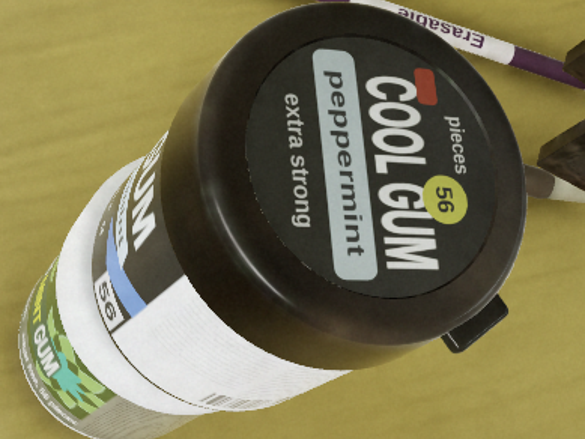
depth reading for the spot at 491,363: 41.8 cm
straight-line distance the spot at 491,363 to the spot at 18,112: 16.5 cm
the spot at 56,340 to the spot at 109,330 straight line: 4.4 cm
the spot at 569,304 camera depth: 43.7 cm
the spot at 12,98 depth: 38.3 cm
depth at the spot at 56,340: 32.2 cm
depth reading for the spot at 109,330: 28.3 cm
